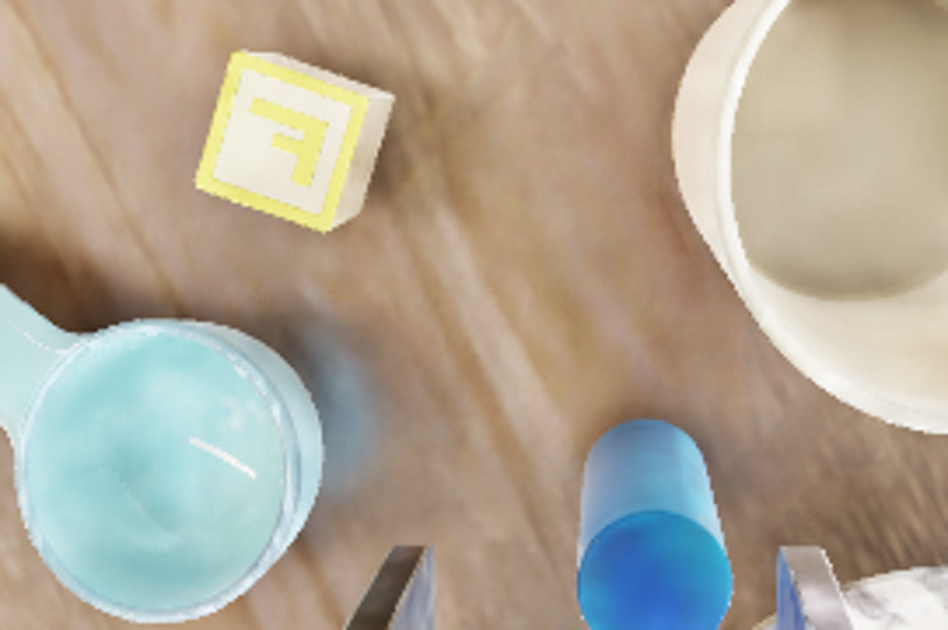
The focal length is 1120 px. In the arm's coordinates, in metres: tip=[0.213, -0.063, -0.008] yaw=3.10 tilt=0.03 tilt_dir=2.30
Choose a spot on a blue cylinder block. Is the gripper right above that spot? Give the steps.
Blue cylinder block: at (666, 544)
Where the gripper would land: (607, 526)
Gap right in the image ≈ 0.011 m
Gap up in the image ≈ -0.004 m
Image right, in the arm's axes = (cos(yaw), sin(yaw)) = (cos(3.10), sin(3.10)) = (-0.999, 0.042)
Image up, in the arm's axes = (-sin(yaw), cos(yaw)) = (-0.042, -0.999)
Move = gap right × image right + gap up × image up = 0.011 × (-0.999, 0.042) + (-0.004) × (-0.042, -0.999) = (-0.011, 0.004) m
New position = tip + move = (0.213, -0.063) + (-0.011, 0.004) = (0.202, -0.059) m
Length of the move = √((-0.011)² + 0.004²) = 0.012 m
Lined up (within 0.02 m)? 0.012 < 0.02, so yes
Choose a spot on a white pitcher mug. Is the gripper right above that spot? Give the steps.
White pitcher mug: at (935, 71)
Where the gripper would land: (607, 526)
Gap right in the image ≈ 0.075 m
Gap up in the image ≈ 0.083 m
Image right, in the arm's axes = (cos(yaw), sin(yaw)) = (cos(3.10), sin(3.10)) = (-0.999, 0.042)
Image up, in the arm's axes = (-sin(yaw), cos(yaw)) = (-0.042, -0.999)
Move = gap right × image right + gap up × image up = 0.075 × (-0.999, 0.042) + 0.083 × (-0.042, -0.999) = (-0.078, -0.080) m
New position = tip + move = (0.213, -0.063) + (-0.078, -0.080) = (0.135, -0.143) m
Length of the move = √((-0.078)² + (-0.080)²) = 0.112 m
Lined up (within 0.02 m)? 0.112 ≥ 0.02, so no
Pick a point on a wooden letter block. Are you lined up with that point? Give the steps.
Wooden letter block: at (306, 124)
Where the gripper would land: (607, 526)
Gap right in the image ≈ -0.060 m
Gap up in the image ≈ 0.074 m
Image right, in the arm's axes = (cos(yaw), sin(yaw)) = (cos(3.10), sin(3.10)) = (-0.999, 0.042)
Image up, in the arm's axes = (-sin(yaw), cos(yaw)) = (-0.042, -0.999)
Move = gap right × image right + gap up × image up = -0.060 × (-0.999, 0.042) + 0.074 × (-0.042, -0.999) = (0.057, -0.076) m
New position = tip + move = (0.213, -0.063) + (0.057, -0.076) = (0.270, -0.139) m
Length of the move = √(0.057² + (-0.076)²) = 0.095 m
Lined up (within 0.02 m)? 0.095 ≥ 0.02, so no
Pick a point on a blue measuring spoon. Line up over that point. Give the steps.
Blue measuring spoon: at (162, 519)
Where the gripper would land: (607, 526)
Gap right in the image ≈ -0.102 m
Gap up in the image ≈ -0.017 m
Image right, in the arm's axes = (cos(yaw), sin(yaw)) = (cos(3.10), sin(3.10)) = (-0.999, 0.042)
Image up, in the arm's axes = (-sin(yaw), cos(yaw)) = (-0.042, -0.999)
Move = gap right × image right + gap up × image up = -0.102 × (-0.999, 0.042) + (-0.017) × (-0.042, -0.999) = (0.103, 0.013) m
New position = tip + move = (0.213, -0.063) + (0.103, 0.013) = (0.316, -0.050) m
Length of the move = √(0.103² + 0.013²) = 0.104 m
Already lined up (within 0.02 m)? 0.104 ≥ 0.02, so no
